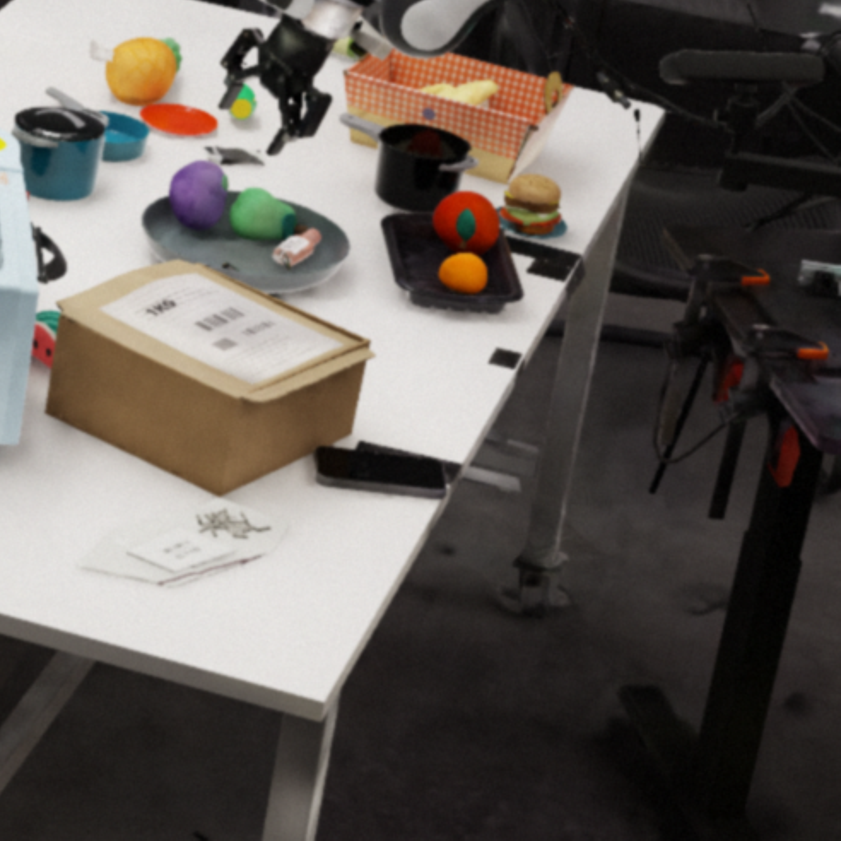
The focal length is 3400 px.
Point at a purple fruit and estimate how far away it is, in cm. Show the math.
Position in the image: (190, 187)
Edge pixels: (199, 160), (199, 230)
Size in the image = 230 - 160 = 70 px
Real size ≈ 8.4 cm
Distance = focal length × real size / size in the image = 3400 × 8.4 / 70 = 408.0 cm
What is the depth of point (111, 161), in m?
4.28
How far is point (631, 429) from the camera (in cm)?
559.5
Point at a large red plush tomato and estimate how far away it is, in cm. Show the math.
Position in the image: (476, 217)
Edge pixels: (444, 200), (490, 245)
Size in the image = √((490 - 444)² + (245 - 200)²) = 64 px
Real size ≈ 7.9 cm
Distance = focal length × real size / size in the image = 3400 × 7.9 / 64 = 419.7 cm
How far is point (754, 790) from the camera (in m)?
4.59
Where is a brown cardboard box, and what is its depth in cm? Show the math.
Position in the image: (212, 409)
Edge pixels: (60, 313), (340, 439)
Size in the image = √((340 - 60)² + (439 - 313)²) = 307 px
Real size ≈ 33.2 cm
Distance = focal length × real size / size in the image = 3400 × 33.2 / 307 = 367.7 cm
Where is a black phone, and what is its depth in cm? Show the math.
Position in the image: (358, 477)
Edge pixels: (312, 464), (445, 480)
Size in the image = √((445 - 312)² + (480 - 464)²) = 134 px
Real size ≈ 14.0 cm
Distance = focal length × real size / size in the image = 3400 × 14.0 / 134 = 355.2 cm
